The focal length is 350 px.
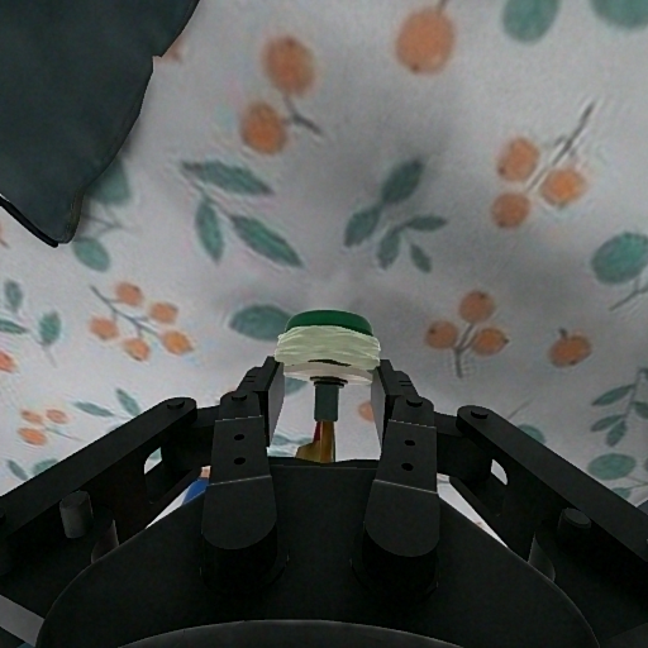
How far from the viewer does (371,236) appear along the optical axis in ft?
0.636

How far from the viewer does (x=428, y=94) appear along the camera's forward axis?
160mm

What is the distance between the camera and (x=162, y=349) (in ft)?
0.787

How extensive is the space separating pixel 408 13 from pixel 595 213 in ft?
0.432

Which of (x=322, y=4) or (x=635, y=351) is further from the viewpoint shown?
(x=635, y=351)

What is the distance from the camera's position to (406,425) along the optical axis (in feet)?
0.297

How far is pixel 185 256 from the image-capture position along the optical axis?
205 millimetres

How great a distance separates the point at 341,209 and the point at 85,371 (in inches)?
8.39

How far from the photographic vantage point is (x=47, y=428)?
28.5 centimetres

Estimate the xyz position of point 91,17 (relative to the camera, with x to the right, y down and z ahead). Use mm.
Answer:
(-96, -127, 146)

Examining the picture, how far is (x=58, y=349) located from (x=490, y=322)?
287 millimetres

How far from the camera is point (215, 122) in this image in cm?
17.0

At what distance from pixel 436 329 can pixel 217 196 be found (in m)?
0.149

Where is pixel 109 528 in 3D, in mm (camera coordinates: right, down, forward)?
(-45, 42, 74)

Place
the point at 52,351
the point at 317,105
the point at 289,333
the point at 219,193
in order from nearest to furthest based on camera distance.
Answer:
1. the point at 289,333
2. the point at 317,105
3. the point at 219,193
4. the point at 52,351

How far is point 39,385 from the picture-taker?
262 mm

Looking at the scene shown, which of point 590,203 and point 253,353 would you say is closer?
point 590,203

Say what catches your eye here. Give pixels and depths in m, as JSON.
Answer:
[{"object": "feathered toy", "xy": [320, 338], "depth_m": 0.128}]
